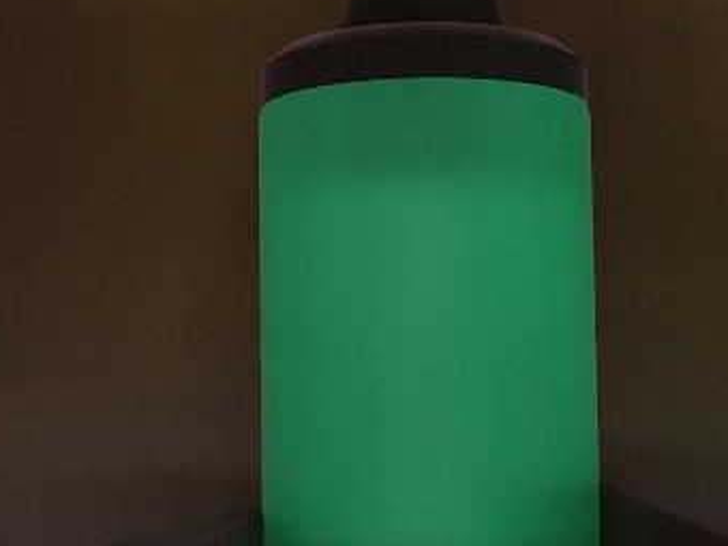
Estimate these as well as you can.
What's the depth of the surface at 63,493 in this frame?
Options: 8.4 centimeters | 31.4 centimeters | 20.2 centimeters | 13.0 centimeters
20.2 centimeters
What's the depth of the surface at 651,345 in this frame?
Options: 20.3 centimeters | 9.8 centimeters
20.3 centimeters
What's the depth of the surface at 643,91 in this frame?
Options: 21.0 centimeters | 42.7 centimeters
21.0 centimeters
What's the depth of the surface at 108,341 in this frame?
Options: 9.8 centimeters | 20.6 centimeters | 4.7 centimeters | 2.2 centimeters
20.6 centimeters
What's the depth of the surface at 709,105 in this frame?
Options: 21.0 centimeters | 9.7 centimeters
21.0 centimeters
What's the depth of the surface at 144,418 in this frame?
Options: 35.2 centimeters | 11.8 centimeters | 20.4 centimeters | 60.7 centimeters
20.4 centimeters
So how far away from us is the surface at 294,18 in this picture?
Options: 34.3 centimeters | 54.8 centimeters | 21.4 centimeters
21.4 centimeters
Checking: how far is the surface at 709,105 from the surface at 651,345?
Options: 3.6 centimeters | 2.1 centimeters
3.6 centimeters
